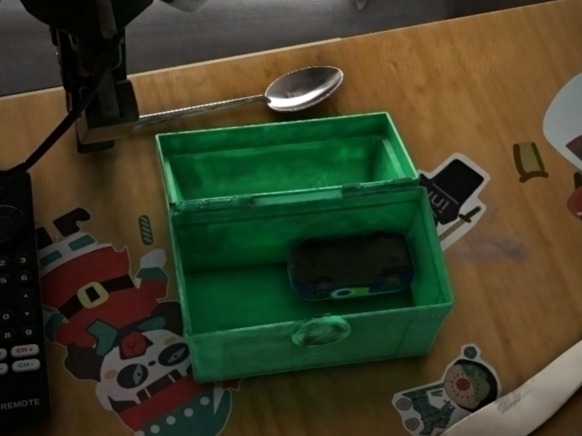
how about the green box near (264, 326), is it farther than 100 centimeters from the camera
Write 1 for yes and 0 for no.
0
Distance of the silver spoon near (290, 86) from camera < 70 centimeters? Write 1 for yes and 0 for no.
0
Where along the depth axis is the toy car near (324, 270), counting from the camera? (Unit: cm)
86.8 centimeters
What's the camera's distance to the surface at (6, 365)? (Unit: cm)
83.5 centimeters
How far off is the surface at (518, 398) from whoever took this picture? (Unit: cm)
85.5 centimeters
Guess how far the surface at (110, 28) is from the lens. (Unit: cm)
75.4 centimeters
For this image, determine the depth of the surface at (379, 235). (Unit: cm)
88.1 centimeters
